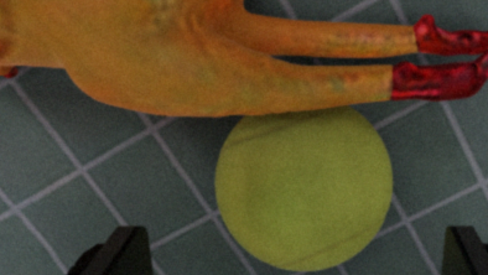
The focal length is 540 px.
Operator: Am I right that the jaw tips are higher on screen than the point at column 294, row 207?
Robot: no
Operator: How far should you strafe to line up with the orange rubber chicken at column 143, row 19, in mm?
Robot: 44 mm to the left
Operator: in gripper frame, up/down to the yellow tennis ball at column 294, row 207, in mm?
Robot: 5 mm up
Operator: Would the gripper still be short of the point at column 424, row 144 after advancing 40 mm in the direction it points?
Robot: yes
